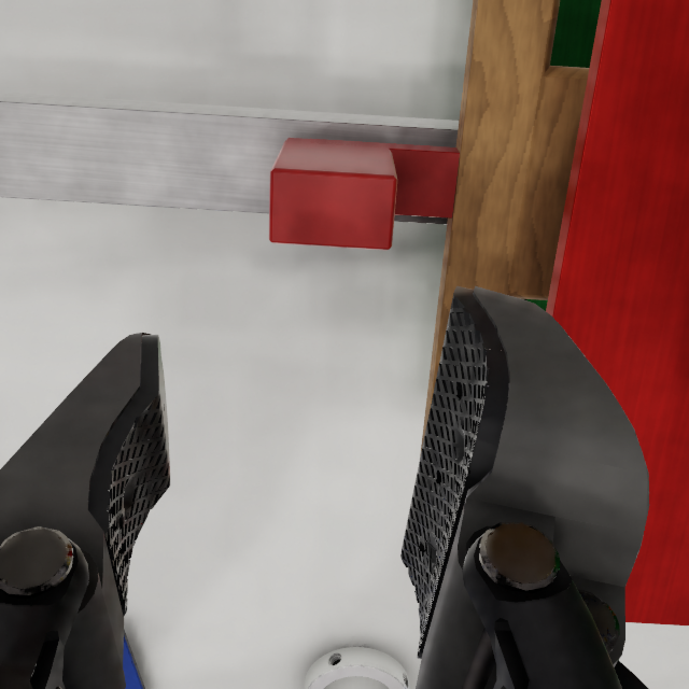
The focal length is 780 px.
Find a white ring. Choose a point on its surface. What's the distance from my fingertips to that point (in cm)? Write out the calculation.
Where the fingertips would meet: pixel (303, 362), depth: about 12.9 cm
White ring: pixel (371, 669), depth: about 33.9 cm
Ahead = object depth - fingertip depth = 33.9 - 12.9 = 21.0 cm
Right of the fingertips: about 1.9 cm
Down from the fingertips: about 13.9 cm
Straight-line distance = sqrt(ahead^2 + right^2 + down^2) = sqrt(21.0^2 + 1.9^2 + 13.9^2) = 25.3 cm
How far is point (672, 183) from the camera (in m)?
0.149
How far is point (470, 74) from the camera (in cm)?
17.6
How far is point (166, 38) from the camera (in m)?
0.244
